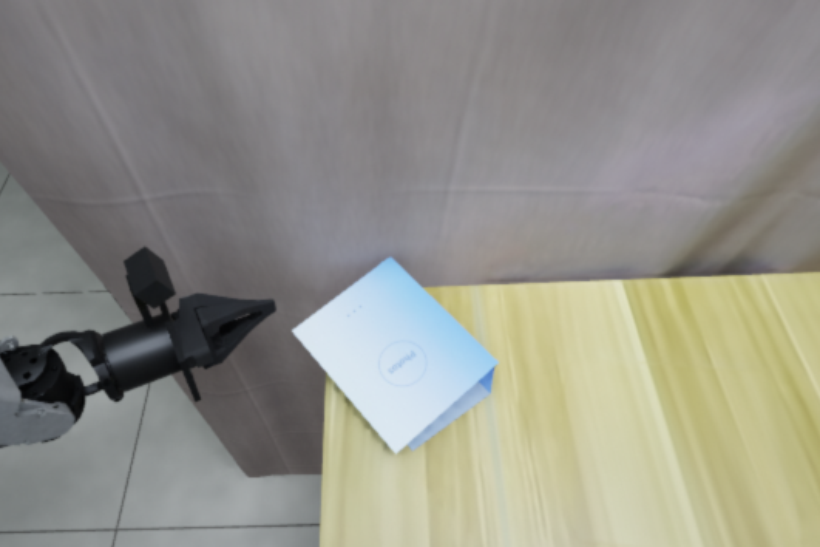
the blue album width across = 15.9 centimetres
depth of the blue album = 50.4 centimetres
